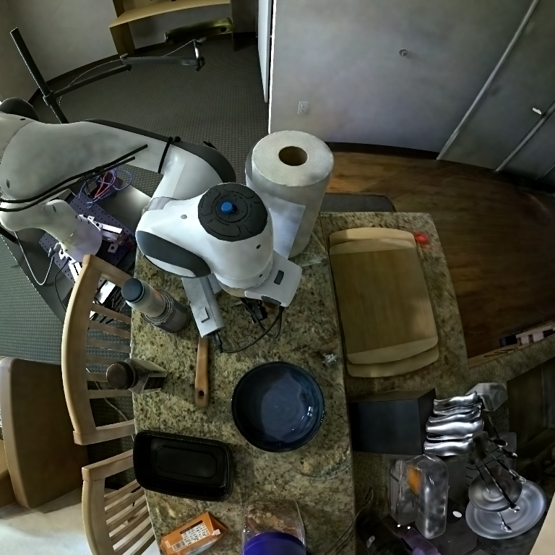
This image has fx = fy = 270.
Operator: Compute the depth of the wooden chair at (x=117, y=277) in camera coordinates.
A. 178.0 centimeters B. 67.6 centimeters C. 109.7 centimeters D. 41.7 centimeters
Robot: B. 67.6 centimeters
Operator: Are the camera and the black tray at (x=199, y=464) separated by more than 30 centimeters?
A. Yes B. No
Robot: A. Yes
Operator: Between the orange food package at (x=180, y=543) and the spot at (x=285, y=31), which is at greater depth?
A. the orange food package at (x=180, y=543) B. the spot at (x=285, y=31)
Robot: B. the spot at (x=285, y=31)
Operator: What depth would a depth sensor at the camera report for the wooden cutting board at (x=374, y=309)?
A. 72.0 centimeters B. 49.3 centimeters
Robot: A. 72.0 centimeters
Operator: What's the z-distance of the wooden spoon at (x=201, y=371) from the camera?
A. 35.0 centimeters B. 55.5 centimeters
Robot: B. 55.5 centimeters
Operator: Between the dark blue bowl at (x=278, y=422) and the bottle at (x=146, y=383), which is at greater depth?
A. the dark blue bowl B. the bottle
Robot: A. the dark blue bowl
Operator: For this image, determine the depth of the spot at (x=293, y=103).
A. 160.3 centimeters B. 85.6 centimeters
Robot: A. 160.3 centimeters
Operator: distance from camera to the spot at (x=268, y=481)?
A. 49.2 centimeters B. 31.8 centimeters
Robot: A. 49.2 centimeters
